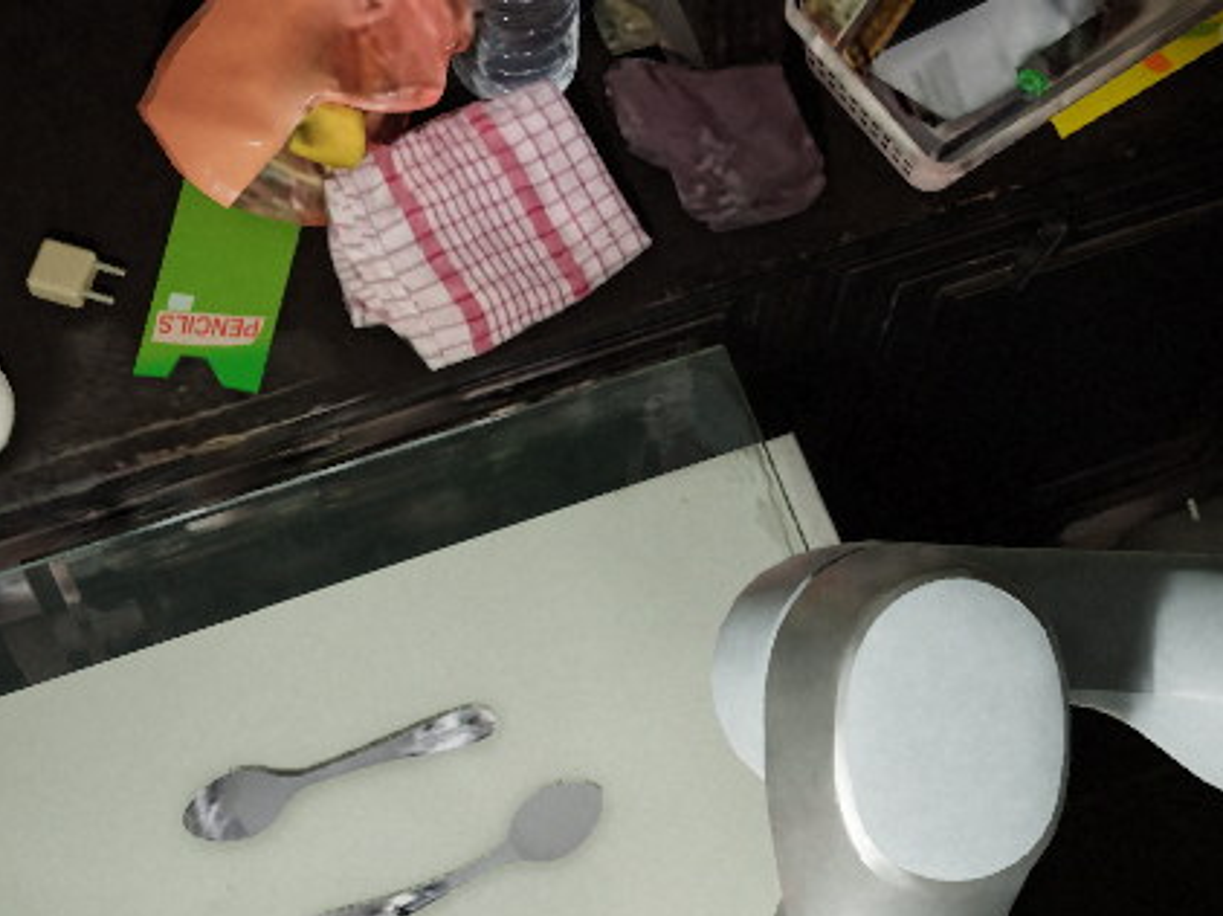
Prompt: Quick check: width of the dark purple rag (m)?
Response: 0.1

Prompt: Would the red checked cloth located at (528, 230) go between two walls 0.41m apart? True or false?
Response: True

Prompt: In the actual world, the red checked cloth located at (528, 230) is how far from the cream power plug located at (68, 276) (m)?
Response: 0.3

